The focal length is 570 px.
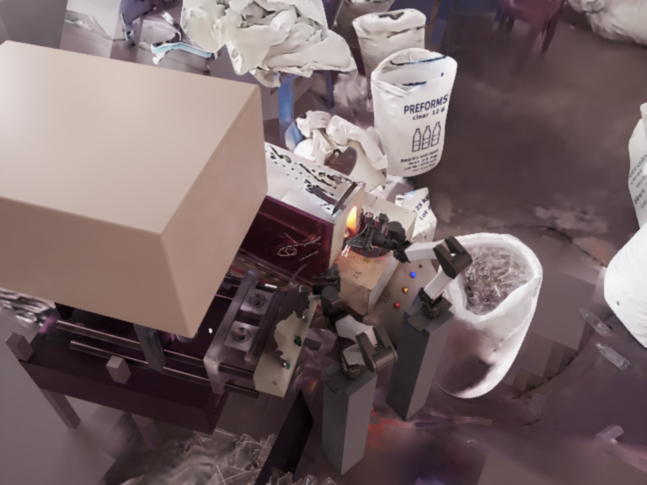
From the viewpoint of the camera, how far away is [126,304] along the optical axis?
161.7 centimetres

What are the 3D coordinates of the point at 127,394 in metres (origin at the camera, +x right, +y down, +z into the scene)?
(-0.778, 0.604, 2.263)

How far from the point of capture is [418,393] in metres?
2.67

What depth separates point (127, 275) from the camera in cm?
150.0

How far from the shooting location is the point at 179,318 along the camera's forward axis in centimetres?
159.3

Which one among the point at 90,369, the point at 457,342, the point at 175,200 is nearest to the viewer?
the point at 175,200

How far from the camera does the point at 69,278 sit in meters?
1.60

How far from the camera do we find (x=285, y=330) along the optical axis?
84.28 inches

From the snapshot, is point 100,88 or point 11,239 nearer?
point 11,239

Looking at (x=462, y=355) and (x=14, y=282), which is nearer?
(x=14, y=282)

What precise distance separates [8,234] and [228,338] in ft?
2.73

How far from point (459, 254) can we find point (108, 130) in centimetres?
119.5

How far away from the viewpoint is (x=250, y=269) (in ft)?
7.51

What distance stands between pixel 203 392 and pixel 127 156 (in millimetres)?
1081

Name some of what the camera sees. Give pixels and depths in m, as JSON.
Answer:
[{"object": "steel mould block", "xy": [238, 335], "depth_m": 2.100}, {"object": "clear plastic bottle", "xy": [622, 361], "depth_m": 3.013}, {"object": "standing white sack", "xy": [414, 126], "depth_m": 3.571}, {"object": "large tan box", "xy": [155, 205], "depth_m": 1.395}, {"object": "big white sack", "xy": [485, 348], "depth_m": 2.499}]

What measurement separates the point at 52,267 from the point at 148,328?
1.306 feet

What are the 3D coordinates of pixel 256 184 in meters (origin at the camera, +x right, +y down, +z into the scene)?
(-0.226, -0.195, 1.924)

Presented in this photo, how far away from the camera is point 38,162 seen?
58.85 inches
